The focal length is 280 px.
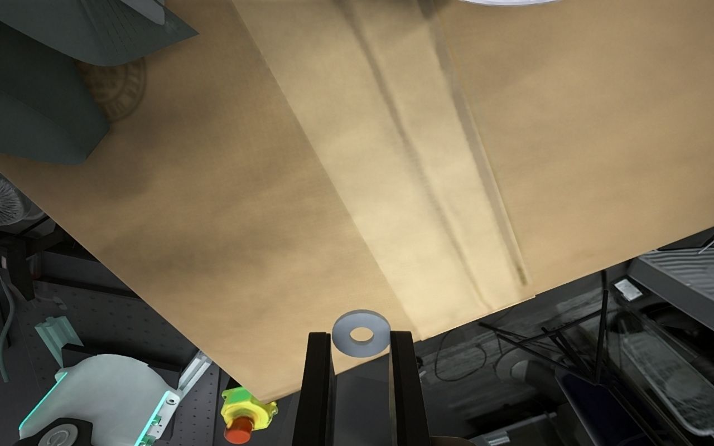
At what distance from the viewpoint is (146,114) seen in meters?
0.13

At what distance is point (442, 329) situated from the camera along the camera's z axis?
0.600 ft

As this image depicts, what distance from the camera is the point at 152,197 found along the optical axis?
0.466 feet

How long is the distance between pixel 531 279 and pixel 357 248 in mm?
108

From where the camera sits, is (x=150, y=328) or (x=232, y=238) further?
(x=150, y=328)

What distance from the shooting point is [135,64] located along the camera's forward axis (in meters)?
0.12

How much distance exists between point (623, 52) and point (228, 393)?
1.956 feet

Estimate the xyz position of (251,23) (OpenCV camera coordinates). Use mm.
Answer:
(-43, -82, 113)

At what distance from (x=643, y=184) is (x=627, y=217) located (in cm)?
1.9

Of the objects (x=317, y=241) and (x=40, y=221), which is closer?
(x=317, y=241)

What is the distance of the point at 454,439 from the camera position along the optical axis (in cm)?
6.0

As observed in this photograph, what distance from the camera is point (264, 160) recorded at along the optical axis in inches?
5.36

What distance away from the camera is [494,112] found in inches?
5.09

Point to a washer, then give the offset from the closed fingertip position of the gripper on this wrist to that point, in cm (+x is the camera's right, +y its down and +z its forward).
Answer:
(352,323), offset (-0.3, -1.1, -0.6)

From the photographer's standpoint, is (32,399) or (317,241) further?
(32,399)

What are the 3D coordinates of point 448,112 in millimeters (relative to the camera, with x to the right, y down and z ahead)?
(43, -52, 129)

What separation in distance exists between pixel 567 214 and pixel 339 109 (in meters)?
0.13

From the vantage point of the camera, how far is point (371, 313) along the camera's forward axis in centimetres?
8.4
